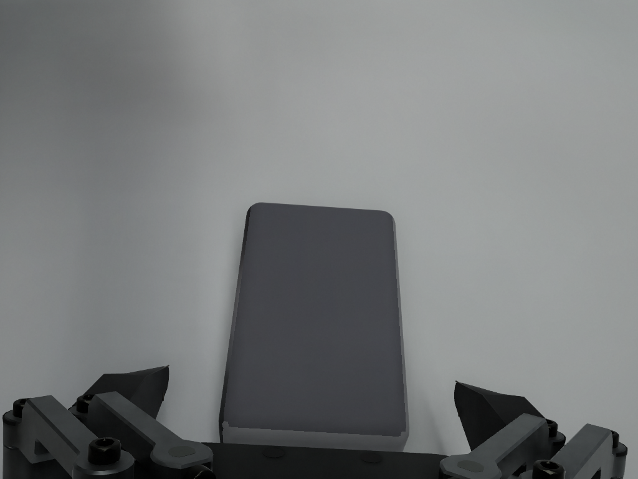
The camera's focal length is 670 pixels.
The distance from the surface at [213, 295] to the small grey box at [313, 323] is 6 centimetres.
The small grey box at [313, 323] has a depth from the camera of 23 centimetres.
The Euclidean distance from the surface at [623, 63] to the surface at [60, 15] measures 35 centimetres.
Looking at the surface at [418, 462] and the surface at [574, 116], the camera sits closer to the surface at [418, 462].
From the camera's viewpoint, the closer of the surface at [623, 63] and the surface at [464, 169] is the surface at [464, 169].
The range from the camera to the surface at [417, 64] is 40 centimetres.
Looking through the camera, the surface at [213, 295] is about 28 centimetres away.
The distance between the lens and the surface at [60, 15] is 41 centimetres.
